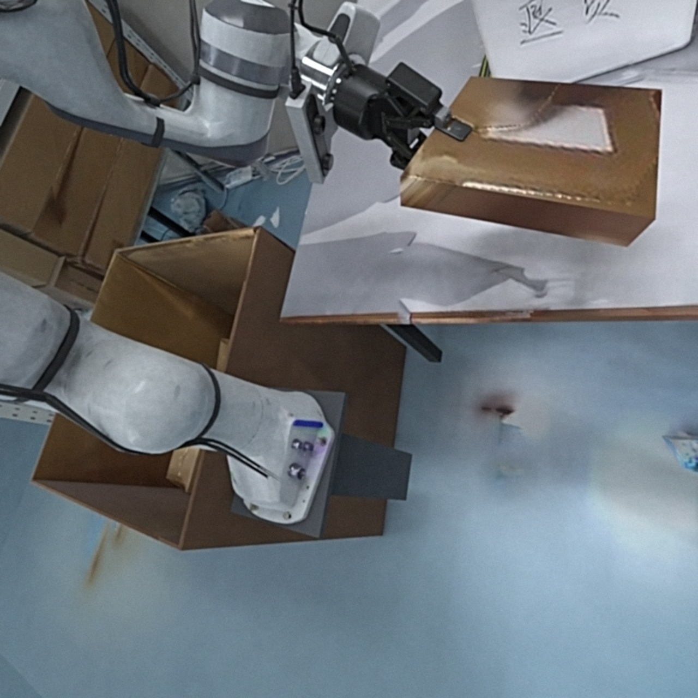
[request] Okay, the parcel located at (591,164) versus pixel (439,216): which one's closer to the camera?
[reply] The parcel located at (591,164).
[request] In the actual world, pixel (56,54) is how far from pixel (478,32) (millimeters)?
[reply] Approx. 817 millimeters.
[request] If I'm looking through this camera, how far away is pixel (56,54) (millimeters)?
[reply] Approx. 352 millimeters.
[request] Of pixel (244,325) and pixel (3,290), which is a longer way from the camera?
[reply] Pixel (244,325).
